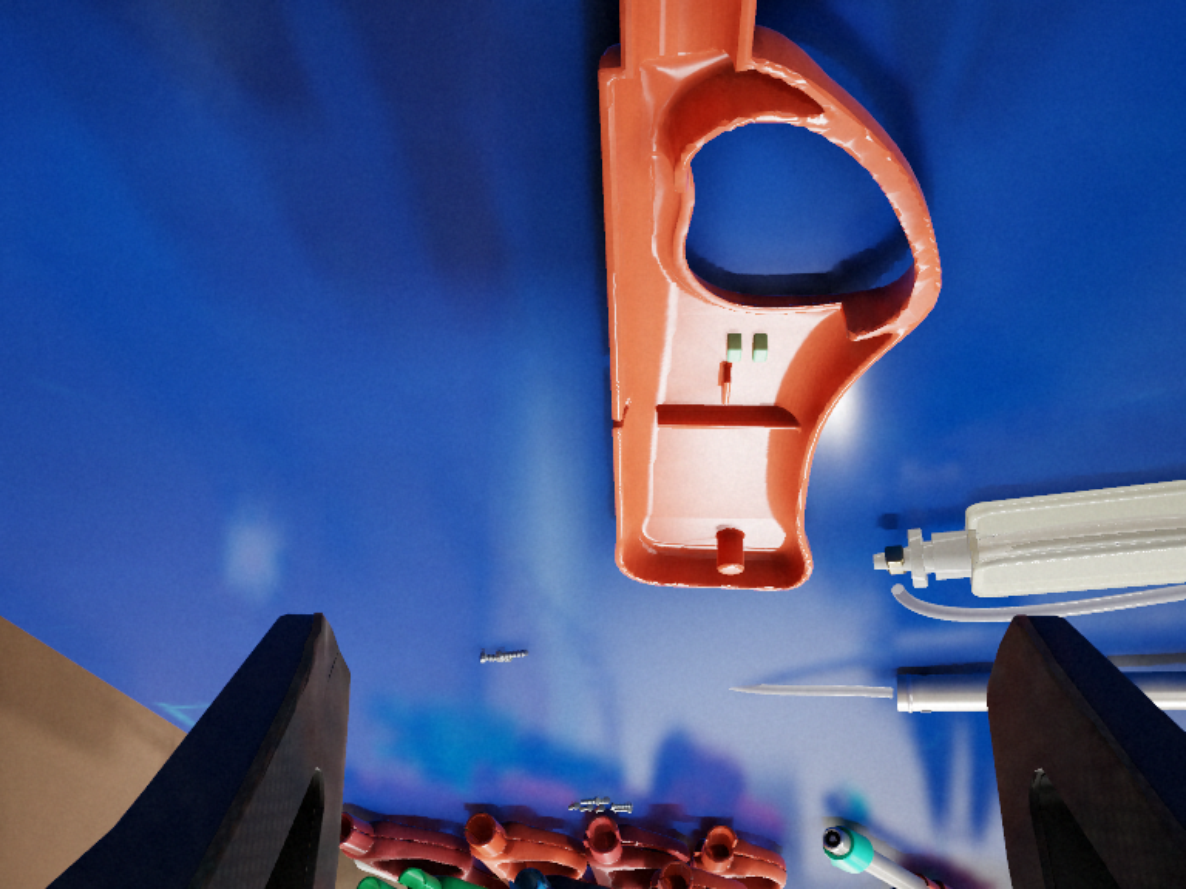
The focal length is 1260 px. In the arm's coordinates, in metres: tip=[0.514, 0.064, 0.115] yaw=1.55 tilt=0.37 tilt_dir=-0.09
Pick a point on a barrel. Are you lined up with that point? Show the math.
Barrel: pixel (955, 698)
Where the gripper would land: (668, 254)
Offset right in the picture ~ 0.075 m
Offset up in the picture ~ -0.166 m
Picture right, in the arm's axes = (cos(yaw), sin(yaw)) = (cos(1.55), sin(1.55)) = (0.021, 1.000)
Picture up, in the arm's axes = (-sin(yaw), cos(yaw)) = (-1.000, 0.021)
Move = offset right * picture right + offset up * picture up = 0.075 * (0.021, 1.000) + (-0.166) * (-1.000, 0.021) = (0.168, 0.072) m
Target = tip + move = (0.514, 0.064) + (0.168, 0.072) = (0.682, 0.136) m
Distance to move = sqrt(0.168**2 + 0.072**2) = 0.183 m
Lined up (within 0.02 m)? 0.183 >= 0.02, so no
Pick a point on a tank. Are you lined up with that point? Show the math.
Tank: pixel (1018, 561)
Where the gripper would land: (668, 254)
Offset right in the picture ~ 0.062 m
Offset up in the picture ~ -0.072 m
Picture right, in the arm's axes = (cos(yaw), sin(yaw)) = (cos(1.55), sin(1.55)) = (0.021, 1.000)
Picture up, in the arm's axes = (-sin(yaw), cos(yaw)) = (-1.000, 0.021)
Move = offset right * picture right + offset up * picture up = 0.062 * (0.021, 1.000) + (-0.072) * (-1.000, 0.021) = (0.073, 0.060) m
Target = tip + move = (0.514, 0.064) + (0.073, 0.060) = (0.587, 0.124) m
Distance to move = sqrt(0.073**2 + 0.060**2) = 0.094 m
Lined up (within 0.02 m)? 0.094 >= 0.02, so no
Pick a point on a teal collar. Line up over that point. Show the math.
Teal collar: pixel (859, 857)
Where the gripper would land: (668, 254)
Offset right in the picture ~ 0.088 m
Offset up in the picture ~ -0.358 m
Picture right, in the arm's axes = (cos(yaw), sin(yaw)) = (cos(1.55), sin(1.55)) = (0.021, 1.000)
Picture up, in the arm's axes = (-sin(yaw), cos(yaw)) = (-1.000, 0.021)
Move = offset right * picture right + offset up * picture up = 0.088 * (0.021, 1.000) + (-0.358) * (-1.000, 0.021) = (0.360, 0.080) m
Target = tip + move = (0.514, 0.064) + (0.360, 0.080) = (0.874, 0.144) m
Distance to move = sqrt(0.360**2 + 0.080**2) = 0.369 m
Already lined up (within 0.02 m)? 0.369 >= 0.02, so no
